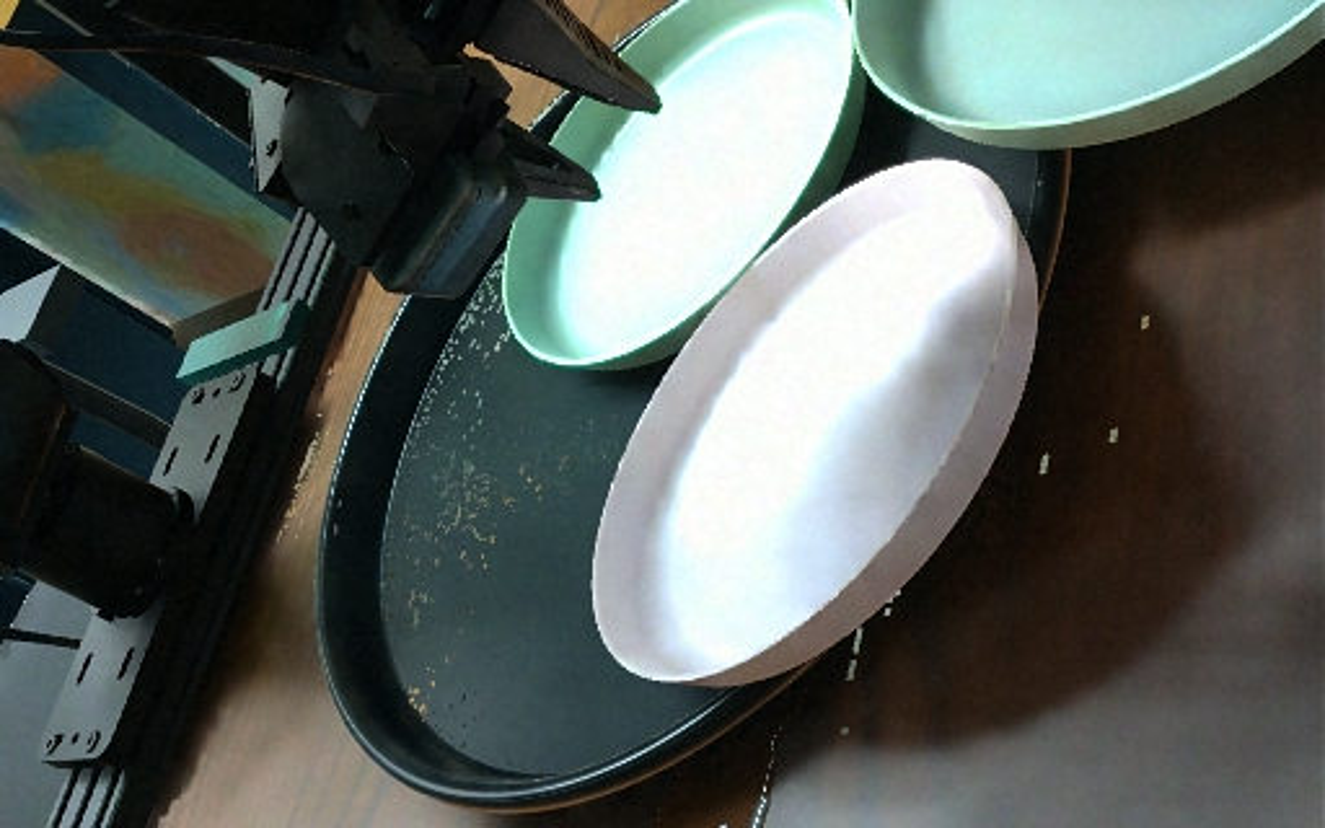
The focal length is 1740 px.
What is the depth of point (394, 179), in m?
0.43
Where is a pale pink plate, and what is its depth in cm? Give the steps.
Location: (863, 397)
Edge pixels: (639, 674), (1001, 193)
Size in the image = sqrt((1001 - 639)**2 + (674 - 193)**2) = 602 px
Actual size ~ 18.3 cm
Distance = focal length * actual size / size in the image = 1740 * 18.3 / 602 = 52.9 cm
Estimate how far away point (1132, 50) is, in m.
0.53
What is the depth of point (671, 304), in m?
0.67
